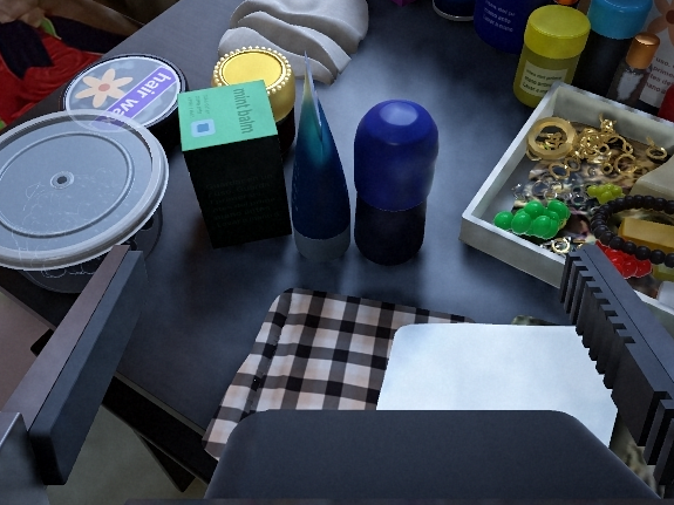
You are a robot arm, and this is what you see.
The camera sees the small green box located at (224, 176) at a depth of 35.2 centimetres.
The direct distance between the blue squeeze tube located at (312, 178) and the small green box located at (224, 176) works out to 5.5 centimetres.
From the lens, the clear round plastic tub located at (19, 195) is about 36.2 centimetres away.
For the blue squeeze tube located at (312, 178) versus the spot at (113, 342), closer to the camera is the spot at (113, 342).
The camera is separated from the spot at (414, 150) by 31.2 centimetres.
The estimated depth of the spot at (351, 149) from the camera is 44.4 centimetres.
